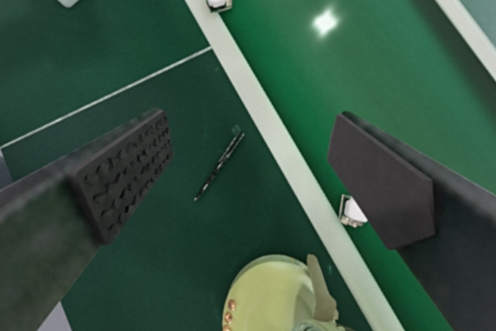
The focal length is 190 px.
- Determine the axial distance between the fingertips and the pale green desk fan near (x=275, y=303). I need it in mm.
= 47
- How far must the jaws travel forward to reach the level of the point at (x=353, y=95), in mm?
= 260
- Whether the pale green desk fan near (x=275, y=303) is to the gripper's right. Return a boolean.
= true
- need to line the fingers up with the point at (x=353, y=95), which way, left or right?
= right
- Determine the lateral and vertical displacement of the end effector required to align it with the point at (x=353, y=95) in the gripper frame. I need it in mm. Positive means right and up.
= (182, -37)
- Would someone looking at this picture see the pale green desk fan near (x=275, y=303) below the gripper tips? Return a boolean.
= true
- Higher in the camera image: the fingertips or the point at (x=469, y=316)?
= the fingertips
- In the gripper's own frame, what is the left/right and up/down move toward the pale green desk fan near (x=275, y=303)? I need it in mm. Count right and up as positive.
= (33, -259)
